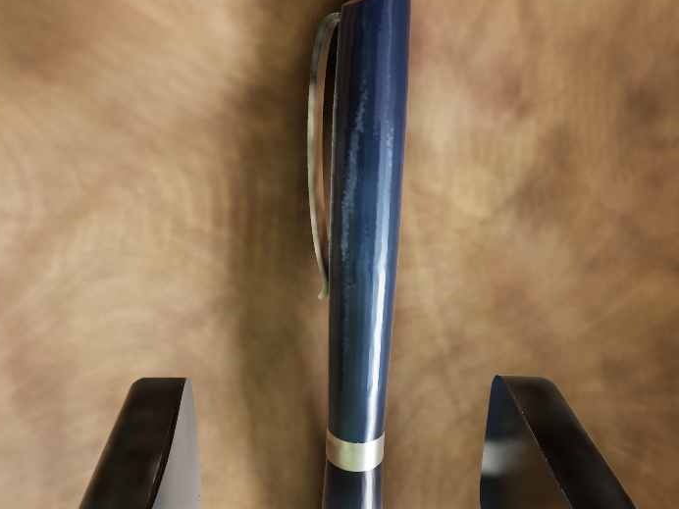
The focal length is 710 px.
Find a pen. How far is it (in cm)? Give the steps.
Location: (375, 229)
Edges: (311, 224), (400, 228)
Span in the image = sqrt((400 - 311)^2 + (228 - 224)^2) = 89 px
Real span: about 1.5 cm
Distance = focal length * real span / span in the image = 710 * 1.5 / 89 = 12.0 cm
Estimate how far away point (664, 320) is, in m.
0.12
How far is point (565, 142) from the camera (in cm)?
12.0
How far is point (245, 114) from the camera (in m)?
0.12
